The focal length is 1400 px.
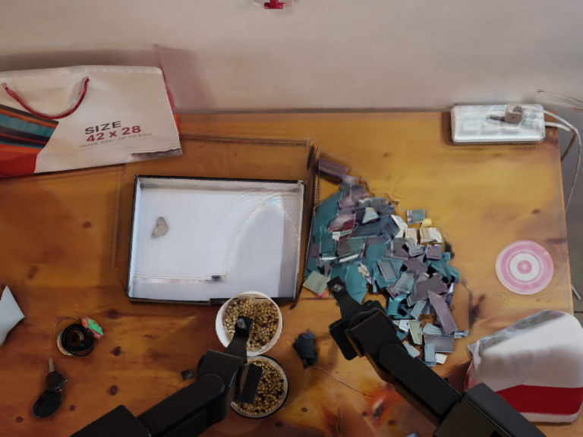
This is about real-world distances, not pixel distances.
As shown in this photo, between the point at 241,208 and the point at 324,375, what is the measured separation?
36.3cm

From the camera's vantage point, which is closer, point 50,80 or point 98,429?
point 98,429

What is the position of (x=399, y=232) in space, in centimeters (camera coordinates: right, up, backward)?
(20.4, -2.6, -264.4)

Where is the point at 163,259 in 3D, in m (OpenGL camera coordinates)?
(-0.241, -0.078, -2.645)

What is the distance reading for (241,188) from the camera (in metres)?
2.692

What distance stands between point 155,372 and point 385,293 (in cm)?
44.7

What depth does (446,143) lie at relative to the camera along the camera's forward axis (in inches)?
106.84

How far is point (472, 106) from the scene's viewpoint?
8.896 feet

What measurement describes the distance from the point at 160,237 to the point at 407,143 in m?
0.509

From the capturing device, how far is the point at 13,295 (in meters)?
2.632

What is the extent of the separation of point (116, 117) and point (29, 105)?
16.3 cm

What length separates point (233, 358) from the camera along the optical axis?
224.9 cm

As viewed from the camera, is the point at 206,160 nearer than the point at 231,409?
No

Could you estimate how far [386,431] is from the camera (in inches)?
99.06

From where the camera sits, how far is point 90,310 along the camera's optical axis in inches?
103.00

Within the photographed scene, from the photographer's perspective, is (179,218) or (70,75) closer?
(70,75)

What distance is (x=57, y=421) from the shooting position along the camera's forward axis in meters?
2.543
